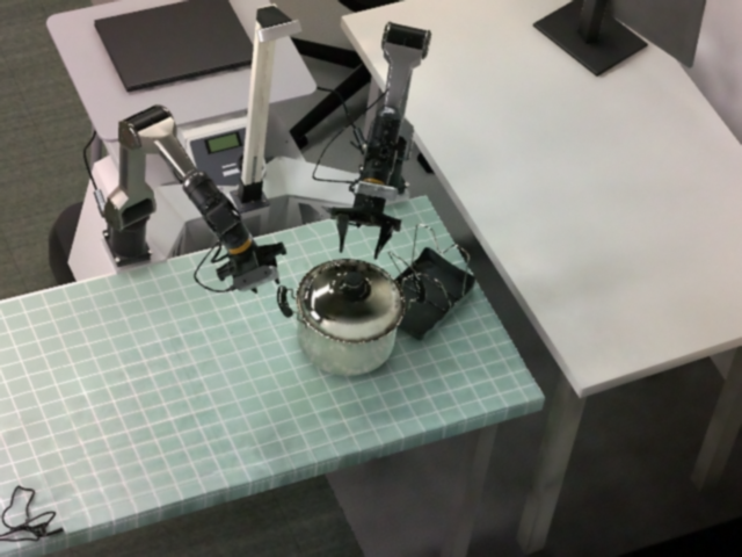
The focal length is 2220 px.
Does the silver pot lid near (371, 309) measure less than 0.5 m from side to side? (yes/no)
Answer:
Yes
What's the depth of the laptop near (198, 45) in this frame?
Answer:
Roughly 5.05 m
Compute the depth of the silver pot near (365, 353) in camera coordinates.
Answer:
Roughly 4.52 m
